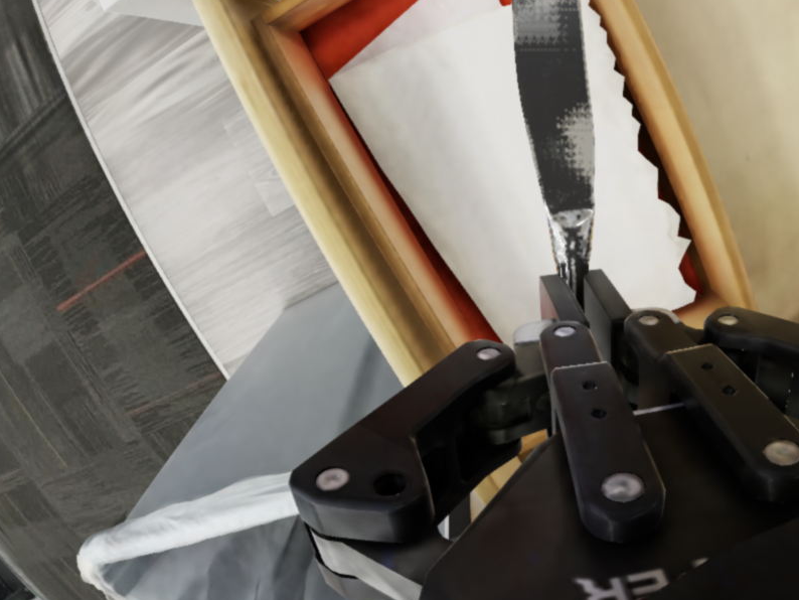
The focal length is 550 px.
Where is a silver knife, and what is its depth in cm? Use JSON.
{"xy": [542, 24], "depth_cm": 14.5}
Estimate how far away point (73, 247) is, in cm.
102.5
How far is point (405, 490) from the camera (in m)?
0.078
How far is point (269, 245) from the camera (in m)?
1.044
